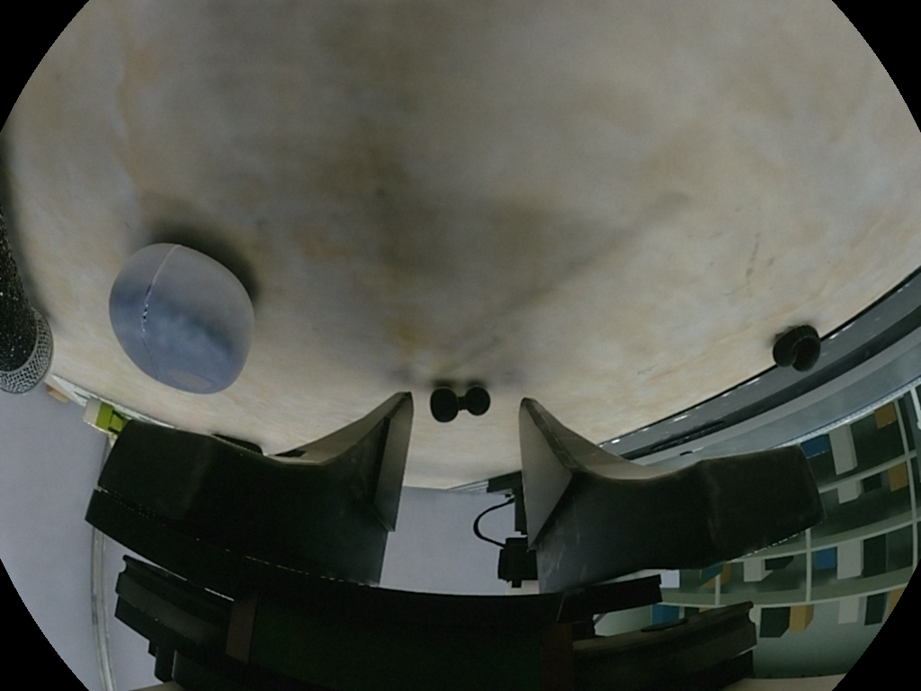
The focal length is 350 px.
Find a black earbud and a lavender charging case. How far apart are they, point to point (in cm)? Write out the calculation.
Black earbud: at (474, 405), depth ≈ 14.4 cm
Lavender charging case: at (157, 327), depth ≈ 6.0 cm
Offset across the image ≈ 8.2 cm
Depth offset = 14.4 - 6.0 = 8.4 cm
Distance = sqrt(offset across the image^2 + depth offset^2) = sqrt(8.2^2 + 8.4^2) = 11.7 cm
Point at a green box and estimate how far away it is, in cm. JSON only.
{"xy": [111, 426], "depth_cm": 26.8}
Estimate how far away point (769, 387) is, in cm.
16.0
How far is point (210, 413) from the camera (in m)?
0.23
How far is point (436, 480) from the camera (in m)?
0.49
